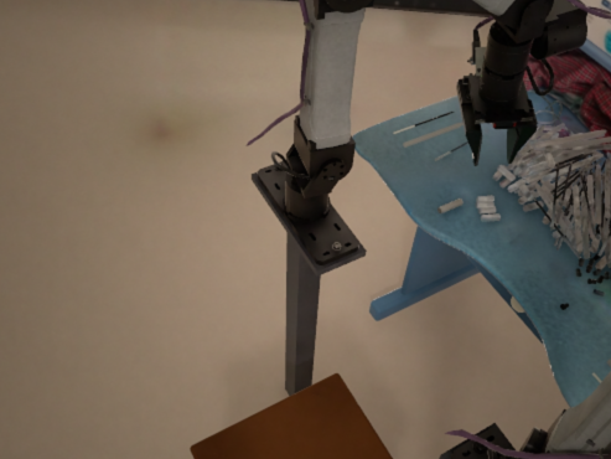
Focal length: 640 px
**Question:** how far away is the spot at <513, 20> from the camera in this shot
**Answer:** About 75.9 centimeters

**Question:** Tell me the distance from the viewpoint to the spot at <517, 65>.
**Answer:** About 82.5 centimeters

**Question:** What's the depth to the spot at <579, 144>?
**Answer:** About 99.8 centimeters

**Question:** Which is closest to the camera between the spot at <306, 61> and the spot at <528, 206>?
**Answer:** The spot at <306, 61>

**Question:** Check: the spot at <324, 26> nearer than 200 centimeters to camera? True or false?
**Answer:** True

**Question:** How much distance separates the camera from the spot at <335, 227>?
**Answer:** About 91.6 centimeters

**Question:** How distant is the spot at <335, 227> from the spot at <528, 206>?
**Answer:** About 30.3 centimeters

